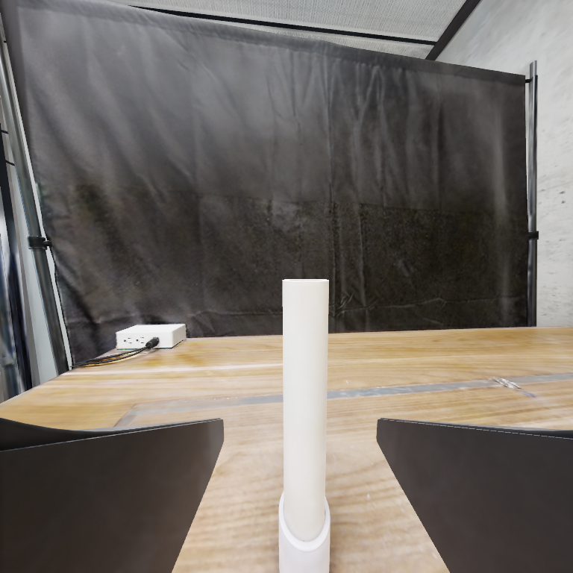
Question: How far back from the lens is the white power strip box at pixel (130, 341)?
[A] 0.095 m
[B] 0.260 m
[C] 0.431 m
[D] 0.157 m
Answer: C

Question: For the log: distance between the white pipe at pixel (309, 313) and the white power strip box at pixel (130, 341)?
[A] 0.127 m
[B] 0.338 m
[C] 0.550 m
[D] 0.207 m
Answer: C

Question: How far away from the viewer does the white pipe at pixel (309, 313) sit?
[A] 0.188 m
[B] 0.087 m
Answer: B

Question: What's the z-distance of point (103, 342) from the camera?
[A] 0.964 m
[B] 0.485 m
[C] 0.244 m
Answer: B

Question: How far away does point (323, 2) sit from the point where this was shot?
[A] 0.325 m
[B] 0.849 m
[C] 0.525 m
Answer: B

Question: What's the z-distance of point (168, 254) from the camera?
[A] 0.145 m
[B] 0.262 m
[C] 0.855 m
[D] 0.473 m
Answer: D

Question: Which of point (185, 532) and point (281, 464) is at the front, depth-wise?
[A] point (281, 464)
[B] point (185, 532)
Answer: B

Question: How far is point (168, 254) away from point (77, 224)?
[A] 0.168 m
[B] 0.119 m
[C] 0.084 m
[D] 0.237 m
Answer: D

